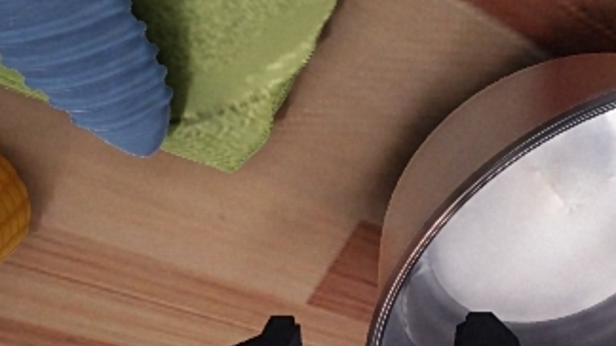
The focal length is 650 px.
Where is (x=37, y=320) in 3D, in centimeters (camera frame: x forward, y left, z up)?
(17.6, 6.3, -3.6)

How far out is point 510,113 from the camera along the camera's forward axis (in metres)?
0.118

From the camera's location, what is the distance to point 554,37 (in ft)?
0.464

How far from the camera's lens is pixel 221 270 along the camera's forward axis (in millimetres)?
171

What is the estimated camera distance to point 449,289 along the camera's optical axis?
175mm

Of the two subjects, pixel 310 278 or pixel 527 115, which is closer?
pixel 527 115

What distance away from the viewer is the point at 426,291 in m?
0.174

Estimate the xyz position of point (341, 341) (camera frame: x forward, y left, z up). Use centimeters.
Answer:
(18.6, -1.0, -4.8)

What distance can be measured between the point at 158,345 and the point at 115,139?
2.90 inches

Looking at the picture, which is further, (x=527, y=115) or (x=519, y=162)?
(x=519, y=162)

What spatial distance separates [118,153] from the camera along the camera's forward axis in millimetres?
154

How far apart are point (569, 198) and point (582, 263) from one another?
2.4 cm

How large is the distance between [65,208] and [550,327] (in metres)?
0.132

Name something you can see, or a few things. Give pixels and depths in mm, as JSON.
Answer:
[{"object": "blue handled spoon", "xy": [52, 35], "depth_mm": 111}]

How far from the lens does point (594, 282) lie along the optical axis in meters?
0.177

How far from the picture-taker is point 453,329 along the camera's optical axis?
179 millimetres

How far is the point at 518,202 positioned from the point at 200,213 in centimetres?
7.8
